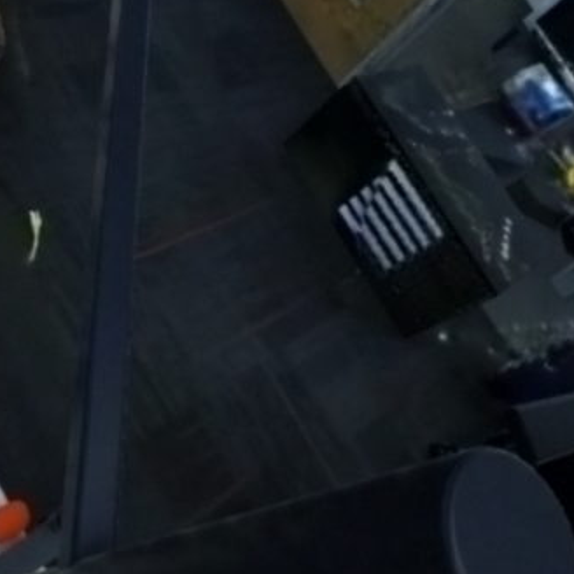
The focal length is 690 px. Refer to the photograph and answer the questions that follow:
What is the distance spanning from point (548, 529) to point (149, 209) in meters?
1.777

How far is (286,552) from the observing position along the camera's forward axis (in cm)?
15.6

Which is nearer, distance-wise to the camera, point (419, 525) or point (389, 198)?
point (419, 525)

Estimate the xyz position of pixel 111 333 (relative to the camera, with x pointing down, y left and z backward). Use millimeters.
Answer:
(22, 86, -329)

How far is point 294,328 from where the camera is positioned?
1.980 m

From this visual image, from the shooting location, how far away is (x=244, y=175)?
83.10 inches

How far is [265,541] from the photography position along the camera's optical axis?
16.5 centimetres

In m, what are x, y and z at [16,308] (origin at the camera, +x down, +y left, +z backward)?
(0.049, 0.611, -1.506)

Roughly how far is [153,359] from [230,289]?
0.333 meters

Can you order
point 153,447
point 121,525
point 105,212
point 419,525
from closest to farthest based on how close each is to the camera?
point 419,525, point 105,212, point 121,525, point 153,447

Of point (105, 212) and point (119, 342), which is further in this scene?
point (105, 212)

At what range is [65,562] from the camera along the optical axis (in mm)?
284

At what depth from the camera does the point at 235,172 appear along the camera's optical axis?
2095mm

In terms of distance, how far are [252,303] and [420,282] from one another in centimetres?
52.6

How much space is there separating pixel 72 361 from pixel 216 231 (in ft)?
1.966

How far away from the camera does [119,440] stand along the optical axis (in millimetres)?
311

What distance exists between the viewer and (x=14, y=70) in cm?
176.3

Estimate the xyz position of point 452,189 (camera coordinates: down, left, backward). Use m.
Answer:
(-0.284, -0.468, -2.076)

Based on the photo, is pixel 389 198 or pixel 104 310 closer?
pixel 104 310

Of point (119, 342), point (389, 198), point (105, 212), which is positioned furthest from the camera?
point (389, 198)

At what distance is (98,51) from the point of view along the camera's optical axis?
77.45 inches

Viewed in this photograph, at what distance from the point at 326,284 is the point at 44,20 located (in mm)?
1125

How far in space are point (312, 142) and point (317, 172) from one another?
0.312 ft
